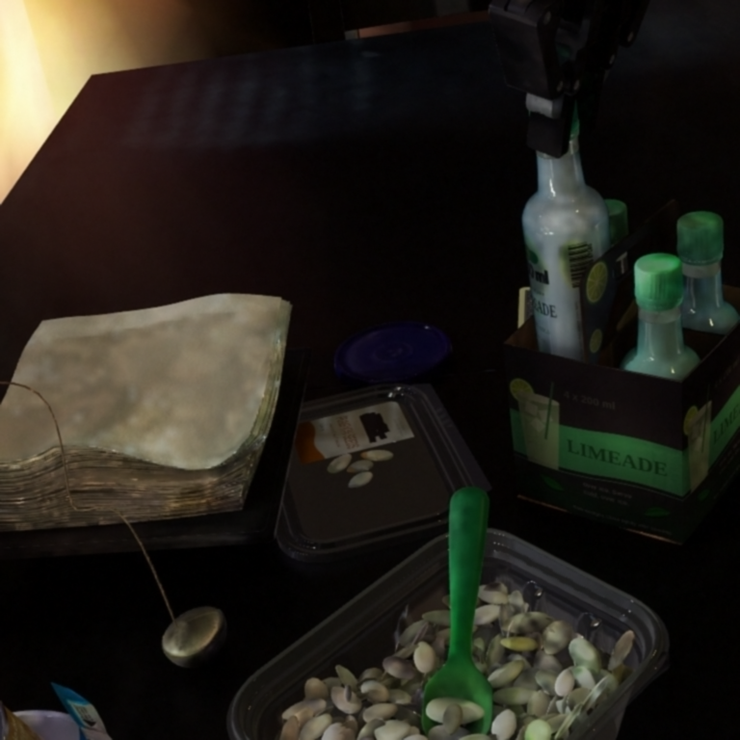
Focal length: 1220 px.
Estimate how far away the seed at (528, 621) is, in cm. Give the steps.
Physical size ≈ 2.3 cm
Endpoints: (502, 626), (548, 619)
Size in pixels = √((548 - 502)² + (626 - 619)²) = 47 px
Distance = focal length · physical size / size in pixels = 1220 · 2.3 / 47 = 59.7 cm
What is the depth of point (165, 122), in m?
1.504
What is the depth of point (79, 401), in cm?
78.5
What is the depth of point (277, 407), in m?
0.831
